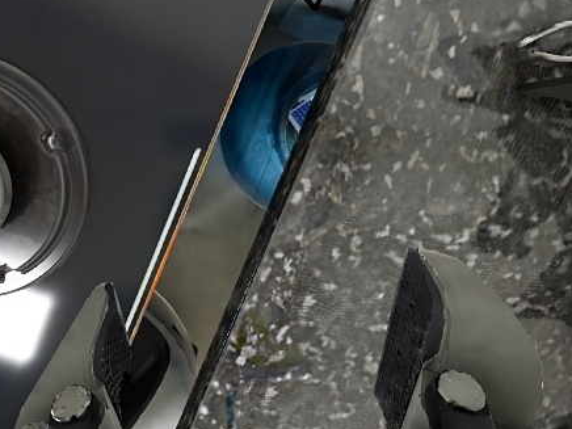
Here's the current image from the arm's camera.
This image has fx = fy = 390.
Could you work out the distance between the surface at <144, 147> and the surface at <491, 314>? roughly 199 mm
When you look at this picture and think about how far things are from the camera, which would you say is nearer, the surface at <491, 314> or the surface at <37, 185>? the surface at <491, 314>
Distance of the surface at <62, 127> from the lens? roughly 211 mm
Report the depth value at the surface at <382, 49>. roughly 221 mm
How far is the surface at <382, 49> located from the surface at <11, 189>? roughly 216 mm
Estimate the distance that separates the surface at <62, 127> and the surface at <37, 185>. roughly 37 mm
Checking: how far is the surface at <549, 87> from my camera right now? roughly 220 mm
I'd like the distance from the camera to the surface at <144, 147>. roughly 227 mm
